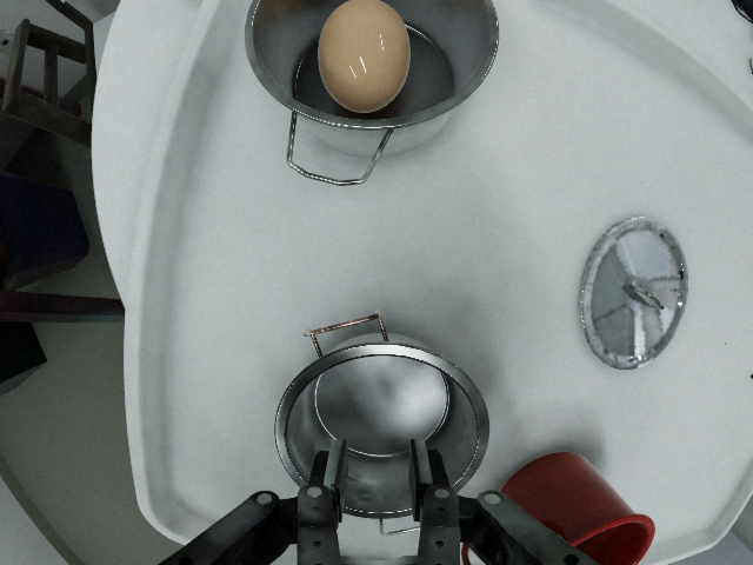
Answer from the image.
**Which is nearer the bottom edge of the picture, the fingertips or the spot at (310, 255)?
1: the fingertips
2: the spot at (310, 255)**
1

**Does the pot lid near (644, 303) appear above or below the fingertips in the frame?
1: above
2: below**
1

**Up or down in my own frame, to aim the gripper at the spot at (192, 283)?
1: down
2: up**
2

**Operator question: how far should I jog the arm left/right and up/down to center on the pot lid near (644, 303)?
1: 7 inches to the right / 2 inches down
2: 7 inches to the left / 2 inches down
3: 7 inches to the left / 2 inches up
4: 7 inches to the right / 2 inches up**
4

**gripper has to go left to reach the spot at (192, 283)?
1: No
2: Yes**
2

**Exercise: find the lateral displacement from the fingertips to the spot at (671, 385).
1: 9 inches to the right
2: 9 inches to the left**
1

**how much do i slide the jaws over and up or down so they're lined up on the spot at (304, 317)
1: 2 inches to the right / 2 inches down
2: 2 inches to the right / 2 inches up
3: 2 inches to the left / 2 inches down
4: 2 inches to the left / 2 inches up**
4

